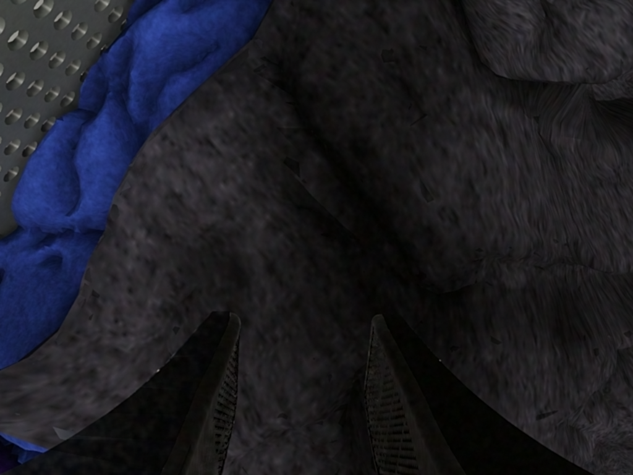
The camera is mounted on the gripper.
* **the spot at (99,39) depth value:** 6.4 inches
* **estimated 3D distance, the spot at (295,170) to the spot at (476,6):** 2.2 inches
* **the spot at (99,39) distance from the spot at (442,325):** 5.2 inches
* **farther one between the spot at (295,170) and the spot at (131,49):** the spot at (131,49)
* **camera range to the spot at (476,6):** 4.7 inches
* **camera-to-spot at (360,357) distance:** 6.2 inches
